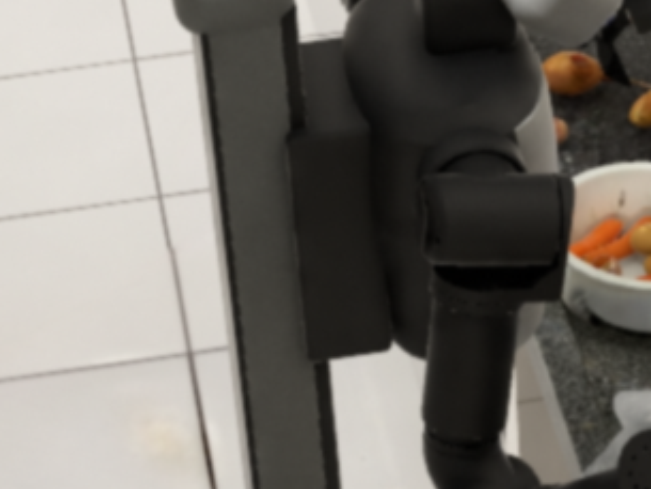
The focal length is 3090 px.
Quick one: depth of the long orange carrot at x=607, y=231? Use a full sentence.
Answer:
The long orange carrot at x=607, y=231 sits 3.71 m from the camera.
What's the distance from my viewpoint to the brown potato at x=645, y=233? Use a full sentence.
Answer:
The brown potato at x=645, y=233 lies at roughly 3.67 m from the camera.
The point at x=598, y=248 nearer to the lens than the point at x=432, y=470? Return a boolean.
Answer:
false
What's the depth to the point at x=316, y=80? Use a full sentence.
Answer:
The camera is separated from the point at x=316, y=80 by 3.07 m.
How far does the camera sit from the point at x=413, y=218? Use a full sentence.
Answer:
From the lens, the point at x=413, y=218 is about 2.93 m away.
